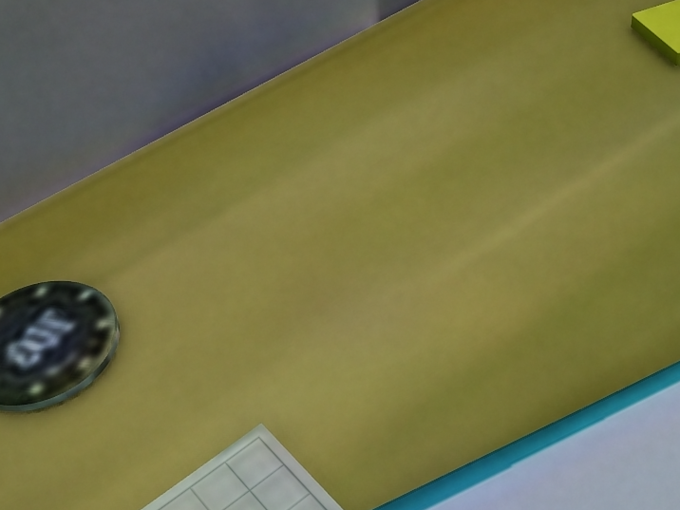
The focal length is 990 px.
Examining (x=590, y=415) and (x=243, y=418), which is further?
(x=243, y=418)

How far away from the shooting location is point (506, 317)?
0.782 feet

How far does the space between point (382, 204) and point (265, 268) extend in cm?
3.8

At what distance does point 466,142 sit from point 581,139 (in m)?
0.033

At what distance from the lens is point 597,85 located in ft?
0.984

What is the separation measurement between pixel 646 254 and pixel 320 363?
0.087 m

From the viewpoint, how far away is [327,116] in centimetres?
30.3

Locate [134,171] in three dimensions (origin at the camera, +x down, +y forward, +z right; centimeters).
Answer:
(-2.5, 29.3, -6.1)

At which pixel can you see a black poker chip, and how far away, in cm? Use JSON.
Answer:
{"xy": [42, 322], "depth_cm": 24.8}

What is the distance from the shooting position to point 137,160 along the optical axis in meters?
0.297

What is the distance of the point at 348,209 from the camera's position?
0.892 feet

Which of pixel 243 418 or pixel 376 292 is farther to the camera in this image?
pixel 376 292

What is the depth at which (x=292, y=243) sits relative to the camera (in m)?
0.264

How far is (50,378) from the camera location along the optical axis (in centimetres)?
23.5

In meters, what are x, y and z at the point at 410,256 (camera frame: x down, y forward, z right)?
(0.000, 0.256, 0.018)

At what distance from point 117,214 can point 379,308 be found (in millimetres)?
85

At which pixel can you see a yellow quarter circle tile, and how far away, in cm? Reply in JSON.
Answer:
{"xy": [679, 18], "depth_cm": 31.1}

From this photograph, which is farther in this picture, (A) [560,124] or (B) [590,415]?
(A) [560,124]

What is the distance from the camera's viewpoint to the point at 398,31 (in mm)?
332
